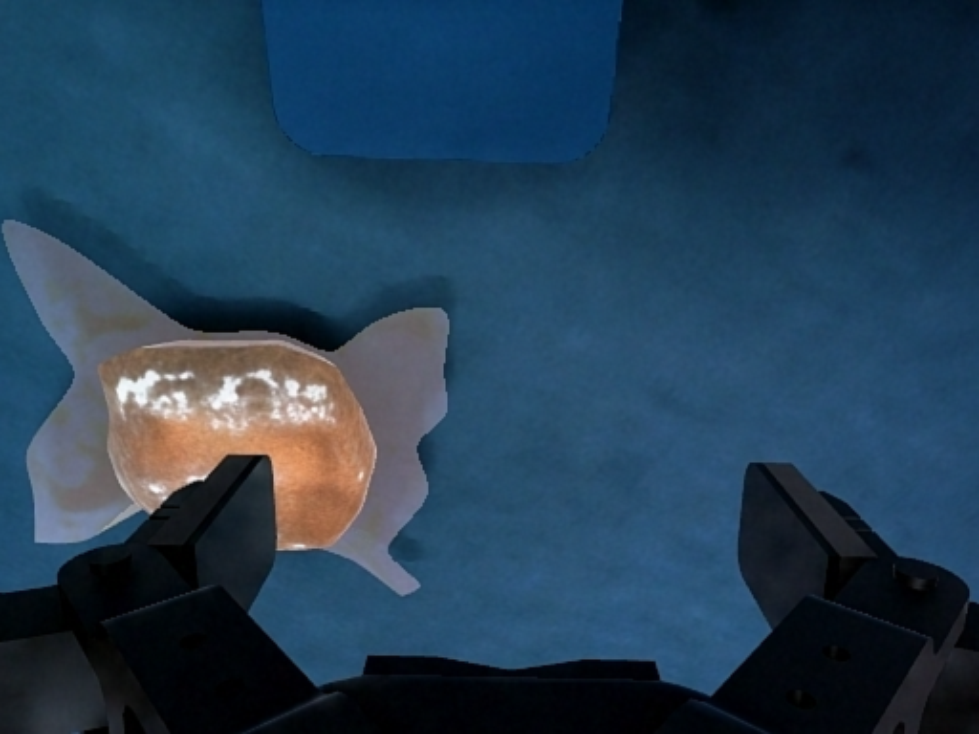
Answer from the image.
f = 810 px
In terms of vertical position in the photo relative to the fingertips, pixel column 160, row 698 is further down.
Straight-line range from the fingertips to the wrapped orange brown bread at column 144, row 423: 11.9 cm.
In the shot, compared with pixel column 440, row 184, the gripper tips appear lower.
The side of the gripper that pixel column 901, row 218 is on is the right.
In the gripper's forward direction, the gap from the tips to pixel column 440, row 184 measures 7.3 cm.
